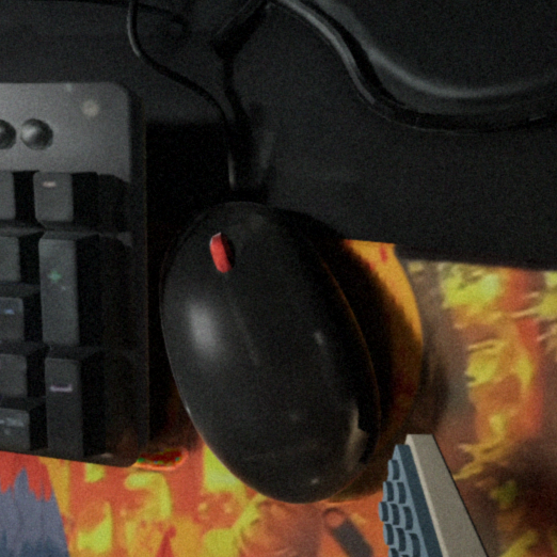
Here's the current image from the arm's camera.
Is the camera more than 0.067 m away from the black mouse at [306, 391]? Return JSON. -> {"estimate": true}
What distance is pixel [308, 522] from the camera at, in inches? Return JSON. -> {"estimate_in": 6.7}
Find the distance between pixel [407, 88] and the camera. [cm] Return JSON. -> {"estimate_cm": 17.6}
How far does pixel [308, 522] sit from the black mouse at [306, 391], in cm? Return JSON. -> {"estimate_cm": 6.0}
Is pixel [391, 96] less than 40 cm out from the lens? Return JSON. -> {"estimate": true}
